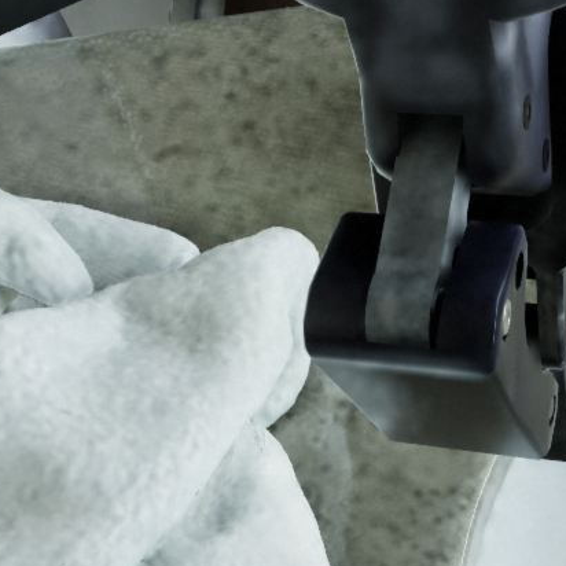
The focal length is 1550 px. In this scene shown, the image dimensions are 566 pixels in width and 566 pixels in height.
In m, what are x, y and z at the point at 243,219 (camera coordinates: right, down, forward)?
(-0.014, -0.023, 0.565)

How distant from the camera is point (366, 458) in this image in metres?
0.498

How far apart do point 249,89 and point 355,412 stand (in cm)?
15.3

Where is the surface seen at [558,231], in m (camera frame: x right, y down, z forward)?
(0.044, -0.008, 0.246)

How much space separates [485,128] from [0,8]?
0.074 meters

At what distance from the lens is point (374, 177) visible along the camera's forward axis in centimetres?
25.3

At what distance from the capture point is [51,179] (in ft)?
1.961

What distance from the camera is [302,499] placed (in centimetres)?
45.7

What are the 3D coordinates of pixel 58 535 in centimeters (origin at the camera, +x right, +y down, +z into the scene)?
(-5.8, 6.5, 40.8)

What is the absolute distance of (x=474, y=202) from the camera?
0.256 m

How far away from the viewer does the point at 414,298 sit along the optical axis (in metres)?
0.208

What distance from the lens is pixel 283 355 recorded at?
46.8 centimetres

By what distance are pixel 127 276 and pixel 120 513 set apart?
144 millimetres

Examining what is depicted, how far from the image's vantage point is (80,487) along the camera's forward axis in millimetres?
416

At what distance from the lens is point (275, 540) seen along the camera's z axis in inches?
17.12
